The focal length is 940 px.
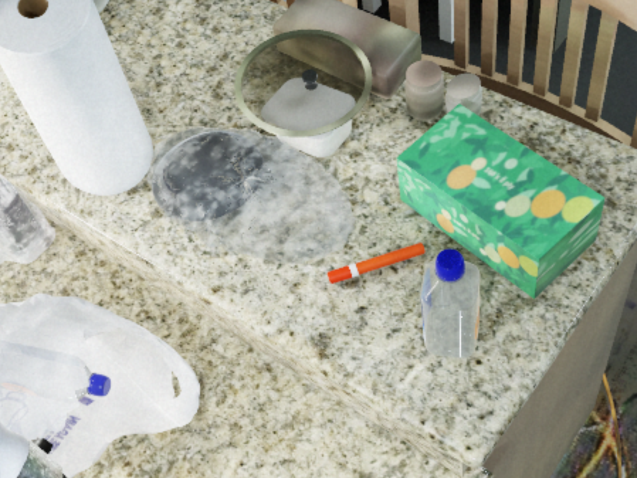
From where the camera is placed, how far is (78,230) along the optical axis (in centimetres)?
142.2

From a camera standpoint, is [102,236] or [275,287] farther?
[102,236]

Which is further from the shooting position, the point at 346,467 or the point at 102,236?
the point at 102,236

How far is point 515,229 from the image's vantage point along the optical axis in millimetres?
1119

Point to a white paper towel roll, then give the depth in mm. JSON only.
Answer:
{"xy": [30, 30], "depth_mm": 1133}

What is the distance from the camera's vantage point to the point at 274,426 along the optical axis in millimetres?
1246

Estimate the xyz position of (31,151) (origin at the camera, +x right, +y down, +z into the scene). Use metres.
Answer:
(-0.439, -0.135, 1.414)

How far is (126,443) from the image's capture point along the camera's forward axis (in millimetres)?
1259

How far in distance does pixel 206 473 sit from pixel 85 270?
390 millimetres

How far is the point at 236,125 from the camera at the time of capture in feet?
4.549

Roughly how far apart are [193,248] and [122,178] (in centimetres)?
15.3

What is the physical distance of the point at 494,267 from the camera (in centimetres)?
119.4

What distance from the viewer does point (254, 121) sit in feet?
4.235

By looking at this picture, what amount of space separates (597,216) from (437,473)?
1.214 feet

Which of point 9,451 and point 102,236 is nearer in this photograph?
point 9,451

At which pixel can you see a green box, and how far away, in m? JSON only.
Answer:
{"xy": [483, 168], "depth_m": 1.172}

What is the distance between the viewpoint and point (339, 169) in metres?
1.318

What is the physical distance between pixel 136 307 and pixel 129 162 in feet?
0.716

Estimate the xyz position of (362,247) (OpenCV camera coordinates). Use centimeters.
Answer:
(5.7, 1.2, 124.4)
